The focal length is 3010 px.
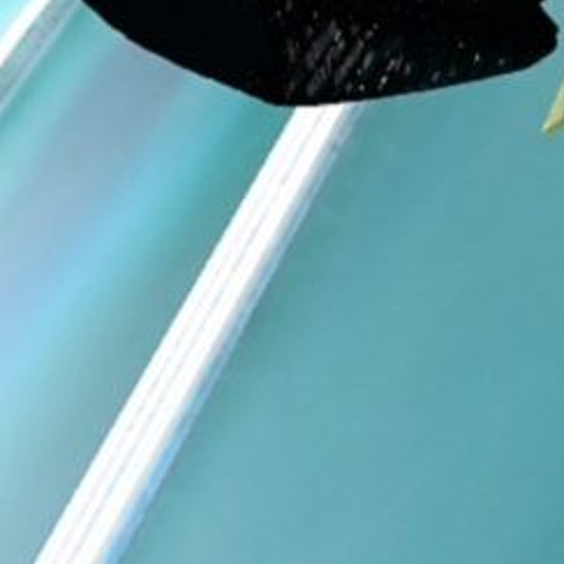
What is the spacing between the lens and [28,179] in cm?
116.3

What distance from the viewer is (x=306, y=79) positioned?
500 millimetres

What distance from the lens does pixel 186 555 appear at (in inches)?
25.93

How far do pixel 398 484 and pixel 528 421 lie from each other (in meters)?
0.04

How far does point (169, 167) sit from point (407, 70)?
478 mm

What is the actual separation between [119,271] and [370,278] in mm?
217

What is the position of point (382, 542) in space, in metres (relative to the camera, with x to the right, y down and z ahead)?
(0.019, 0.050, 0.574)

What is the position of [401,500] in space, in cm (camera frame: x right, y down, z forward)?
(2.3, 4.2, 58.4)

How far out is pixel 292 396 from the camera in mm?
690

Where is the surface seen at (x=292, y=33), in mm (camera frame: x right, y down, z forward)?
(2, -41, 496)

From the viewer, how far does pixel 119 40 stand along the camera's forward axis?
1.26m

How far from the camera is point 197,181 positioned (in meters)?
0.94

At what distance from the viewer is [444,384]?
61.7cm

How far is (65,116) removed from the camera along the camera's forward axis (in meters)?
1.21

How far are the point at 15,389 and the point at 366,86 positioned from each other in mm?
410

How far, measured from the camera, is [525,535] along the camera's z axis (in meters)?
0.52

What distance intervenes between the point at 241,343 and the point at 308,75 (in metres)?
0.26

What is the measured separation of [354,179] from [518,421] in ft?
0.78
